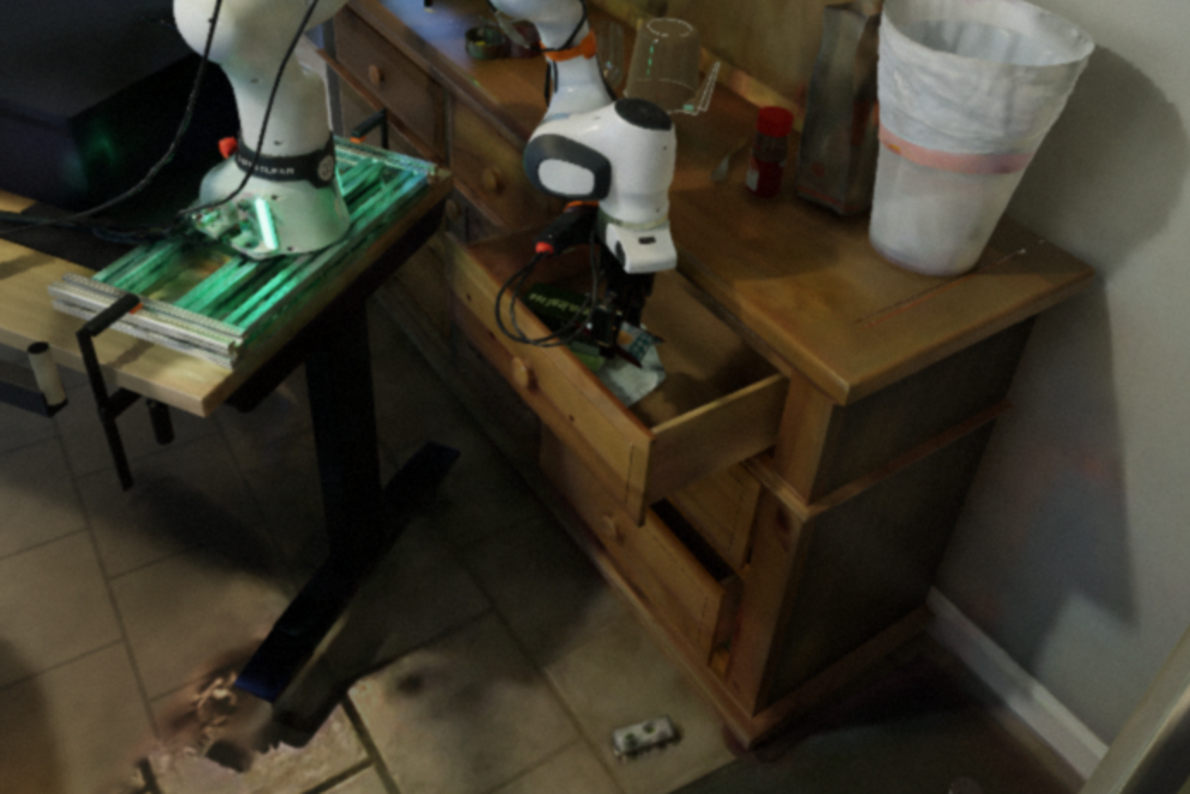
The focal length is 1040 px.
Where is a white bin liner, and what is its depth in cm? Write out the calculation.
Position in the image: (941, 103)
Edges: (877, 66), (1069, 95)
Size in the image = sqrt((1069 - 877)^2 + (95 - 66)^2) = 194 px
Actual size: about 22.8 cm
Depth = focal length * actual size / size in the image = 1040 * 22.8 / 194 = 122.2 cm
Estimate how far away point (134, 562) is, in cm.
195.9
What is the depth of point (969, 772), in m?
1.764
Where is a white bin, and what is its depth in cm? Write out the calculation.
Position in the image: (935, 227)
Edges: (872, 202), (995, 224)
Size in the image = sqrt((995 - 872)^2 + (224 - 202)^2) = 125 px
Actual size: about 16.3 cm
Depth = focal length * actual size / size in the image = 1040 * 16.3 / 125 = 135.6 cm
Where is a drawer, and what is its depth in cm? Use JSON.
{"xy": [385, 62], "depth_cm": 214.7}
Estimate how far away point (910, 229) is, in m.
1.372
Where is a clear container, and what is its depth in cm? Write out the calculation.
Position in the image: (661, 71)
Edges: (632, 57), (716, 75)
Size in the image = sqrt((716 - 632)^2 + (75 - 57)^2) = 86 px
Actual size: about 14.3 cm
Depth = focal length * actual size / size in the image = 1040 * 14.3 / 86 = 172.9 cm
